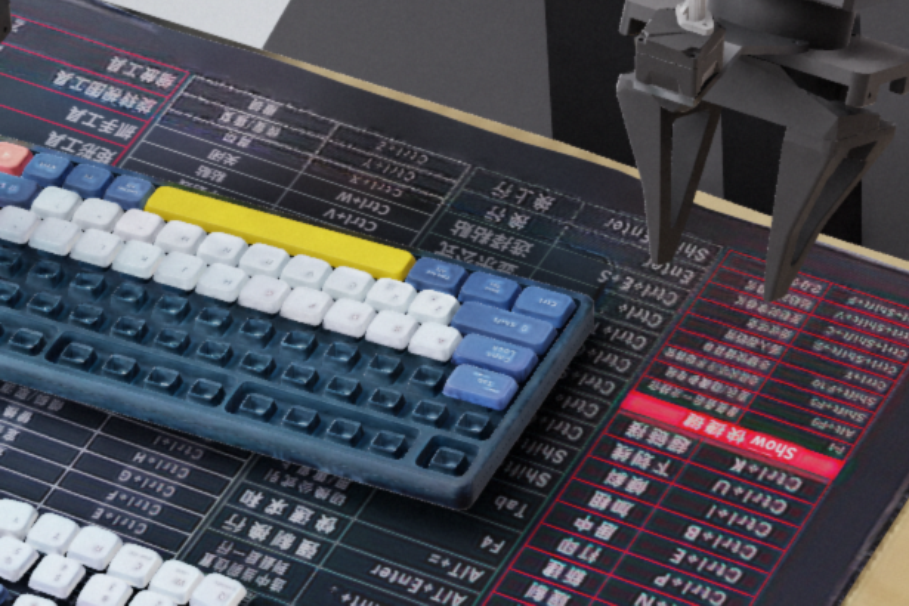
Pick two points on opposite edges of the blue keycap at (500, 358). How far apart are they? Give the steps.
True size ≈ 3.2 cm
Opposite edges: (456, 346), (532, 367)
Size in the image = √((532 − 456)² + (367 − 346)²) = 79 px
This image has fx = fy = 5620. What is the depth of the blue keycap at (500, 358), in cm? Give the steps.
Distance = focal length × true size / size in the image = 5620 × 3.2 / 79 = 227.6 cm
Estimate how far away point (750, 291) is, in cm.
229.6
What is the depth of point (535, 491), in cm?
221.5
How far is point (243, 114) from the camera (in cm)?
238.1
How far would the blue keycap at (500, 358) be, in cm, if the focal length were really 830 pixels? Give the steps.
Distance = focal length × true size / size in the image = 830 × 3.2 / 79 = 33.6 cm
